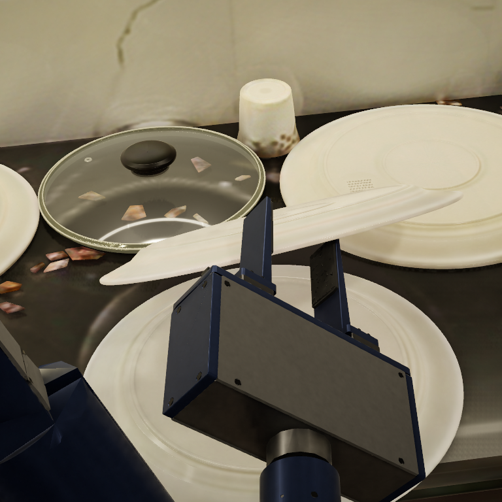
Question: Is the small white cup located at column 268, row 140's width under 4 cm? Yes or no?
Answer: no

Question: What's the depth of the small white cup located at column 268, row 140 in this frame in centimeters? Tell me briefly.
Answer: I'd say 108.4 cm.

Question: What's the end-to-end length of the small white cup located at column 268, row 140 in centimeters? Tell me briefly.
Answer: I make the small white cup located at column 268, row 140 about 8.8 cm.

Question: ok so the white plate located at column 286, row 224 and the glass lid, which one is further away from the camera in this shot
Tell me briefly.
Answer: Looks like the glass lid.

